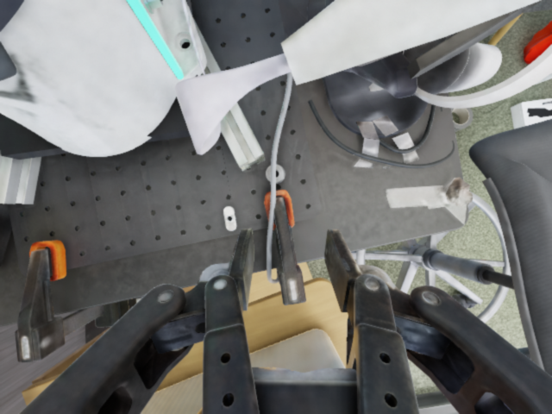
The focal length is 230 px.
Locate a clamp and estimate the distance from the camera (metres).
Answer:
(296, 295), 0.191 metres

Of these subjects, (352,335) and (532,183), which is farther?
(532,183)

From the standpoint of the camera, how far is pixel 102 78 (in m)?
0.139

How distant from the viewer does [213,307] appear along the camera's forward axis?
7.5 centimetres

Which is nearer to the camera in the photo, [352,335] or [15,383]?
[352,335]

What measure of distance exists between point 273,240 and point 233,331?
0.175m

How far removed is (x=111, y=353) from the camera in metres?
0.063

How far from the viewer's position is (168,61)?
0.166 meters

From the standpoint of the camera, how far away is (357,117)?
235mm

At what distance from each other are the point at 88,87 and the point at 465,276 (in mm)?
804

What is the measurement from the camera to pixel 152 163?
22.7 centimetres

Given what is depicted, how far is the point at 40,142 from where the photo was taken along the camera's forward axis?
190 millimetres

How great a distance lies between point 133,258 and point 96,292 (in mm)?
52

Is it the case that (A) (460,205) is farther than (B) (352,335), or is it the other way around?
(A) (460,205)

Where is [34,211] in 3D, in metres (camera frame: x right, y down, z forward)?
(-0.239, 0.005, 0.225)

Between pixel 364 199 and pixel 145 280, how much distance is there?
9.63 inches

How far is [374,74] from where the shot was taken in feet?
0.521

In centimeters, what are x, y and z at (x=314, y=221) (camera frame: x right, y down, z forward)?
(4.0, 1.5, 23.9)
